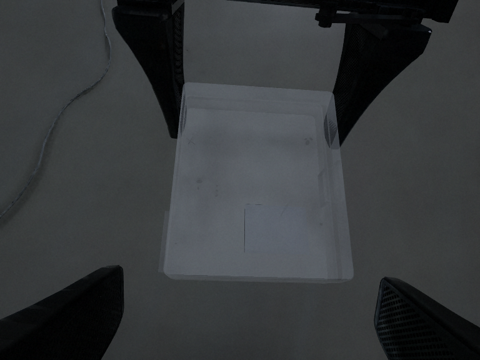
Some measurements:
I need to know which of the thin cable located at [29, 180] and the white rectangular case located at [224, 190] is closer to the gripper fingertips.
The white rectangular case.

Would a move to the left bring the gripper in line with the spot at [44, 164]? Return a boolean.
True

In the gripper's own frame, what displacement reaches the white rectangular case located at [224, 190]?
Left: 0.5 inches; up: 1.1 inches; forward: 1.8 inches.

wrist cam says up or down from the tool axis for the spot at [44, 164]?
Up.

